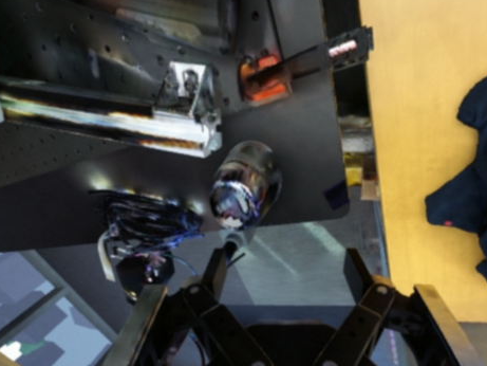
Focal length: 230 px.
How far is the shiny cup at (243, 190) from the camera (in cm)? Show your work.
True size ≈ 9.7 cm
Edge pixels: (220, 224), (271, 149)
Size in pixels = √((271 - 220)² + (224 - 149)²) = 91 px
Distance from the camera = focal length · true size / size in pixels = 230 · 9.7 / 91 = 24.5 cm
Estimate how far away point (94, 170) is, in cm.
33.7
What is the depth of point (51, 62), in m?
0.252
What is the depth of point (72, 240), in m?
0.445
